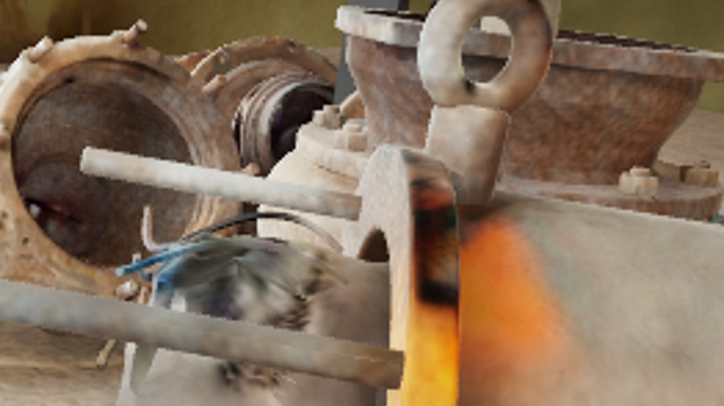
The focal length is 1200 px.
Operator: the depth at pixel x=606, y=227?
Robot: 37.4 cm
Operator: Camera distance of pixel x=286, y=114?
Robot: 124.7 cm
Operator: How far is pixel x=623, y=200 located from pixel x=286, y=114?
Robot: 64.1 cm
Operator: Is the distance from the camera to pixel x=272, y=84 greater than the distance to pixel x=484, y=399? Yes or no?
Robot: Yes
Operator: What's the depth of pixel x=247, y=357 in this frame?
Robot: 29.4 cm
Operator: What's the depth to pixel x=661, y=183?
Robot: 72.7 cm
Operator: What's the camera depth reading for pixel x=623, y=200?
Robot: 65.1 cm
